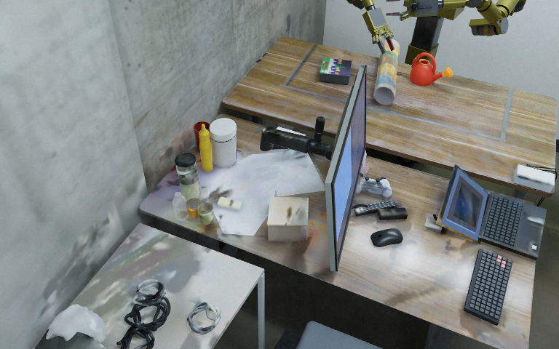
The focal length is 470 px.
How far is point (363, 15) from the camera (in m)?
2.25
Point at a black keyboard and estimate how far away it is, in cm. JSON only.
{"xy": [486, 278], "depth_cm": 158.7}
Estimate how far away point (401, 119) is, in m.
2.16
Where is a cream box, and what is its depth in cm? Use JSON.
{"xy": [295, 206], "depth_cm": 169.0}
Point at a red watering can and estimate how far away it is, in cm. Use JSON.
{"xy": [418, 77], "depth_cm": 234.9}
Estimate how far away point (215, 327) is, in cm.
146.9
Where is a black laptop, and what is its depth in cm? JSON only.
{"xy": [490, 211], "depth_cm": 180.9}
